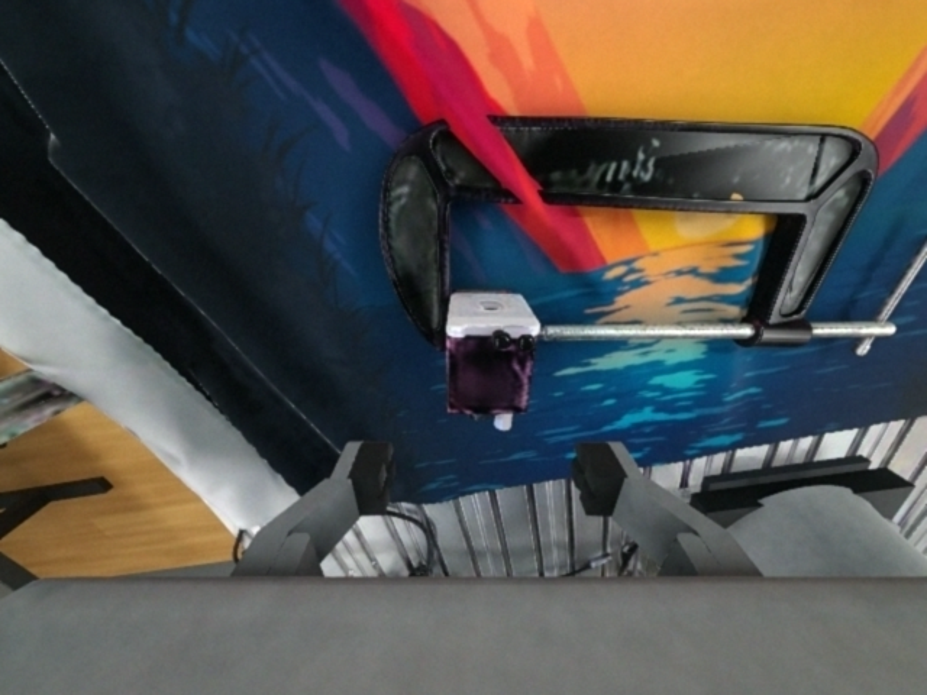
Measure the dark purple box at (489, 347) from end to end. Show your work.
Real size ~ 9.0 cm
Edges: (481, 421), (497, 289)
Apparent size = sqrt((497 - 481)**2 + (421 - 289)**2) = 133 px
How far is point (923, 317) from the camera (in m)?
0.236
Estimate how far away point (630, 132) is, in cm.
16.8
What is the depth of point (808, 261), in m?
0.199
